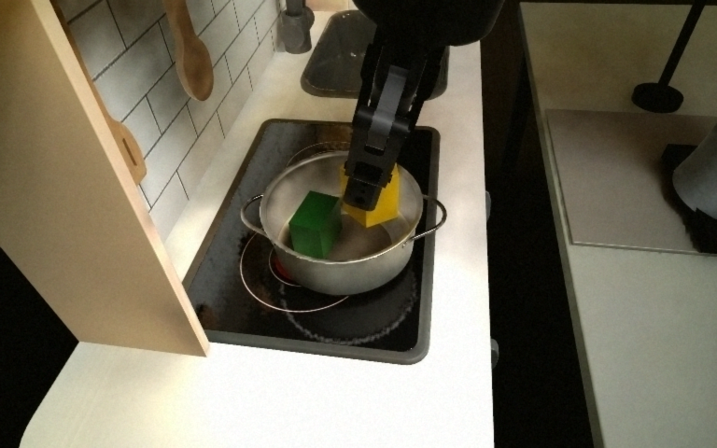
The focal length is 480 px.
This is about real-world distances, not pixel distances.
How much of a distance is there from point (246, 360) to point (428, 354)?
126mm

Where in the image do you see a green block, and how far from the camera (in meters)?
(316, 212), 0.375 meters

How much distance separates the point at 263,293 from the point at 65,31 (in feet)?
0.689

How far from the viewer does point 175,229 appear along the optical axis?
428 millimetres

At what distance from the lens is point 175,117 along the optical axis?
41.9 cm

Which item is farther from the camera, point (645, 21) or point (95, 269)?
point (645, 21)

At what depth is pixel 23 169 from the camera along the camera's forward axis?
226 mm

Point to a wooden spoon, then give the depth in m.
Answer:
(197, 77), 0.392 m

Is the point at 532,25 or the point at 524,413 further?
the point at 532,25

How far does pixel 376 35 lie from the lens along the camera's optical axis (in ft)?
0.871

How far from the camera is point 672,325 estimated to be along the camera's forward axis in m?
0.477

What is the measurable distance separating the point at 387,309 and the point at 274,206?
0.395ft

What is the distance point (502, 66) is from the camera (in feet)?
5.627

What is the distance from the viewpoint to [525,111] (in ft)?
3.780

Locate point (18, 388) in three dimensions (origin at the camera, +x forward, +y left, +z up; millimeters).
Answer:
(922, 651, -315)

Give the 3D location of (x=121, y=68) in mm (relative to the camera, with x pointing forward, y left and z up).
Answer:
(345, 169, 111)

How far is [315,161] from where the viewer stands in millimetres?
400

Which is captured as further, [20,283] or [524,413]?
[20,283]

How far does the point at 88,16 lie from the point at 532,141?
1.294m
